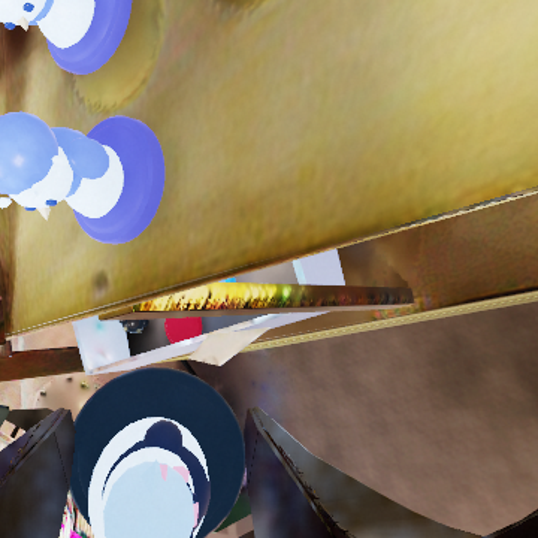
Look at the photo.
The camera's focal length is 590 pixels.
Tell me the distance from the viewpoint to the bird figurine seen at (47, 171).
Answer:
Approx. 0.180 metres.
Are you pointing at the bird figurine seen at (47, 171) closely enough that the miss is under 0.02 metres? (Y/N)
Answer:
N.
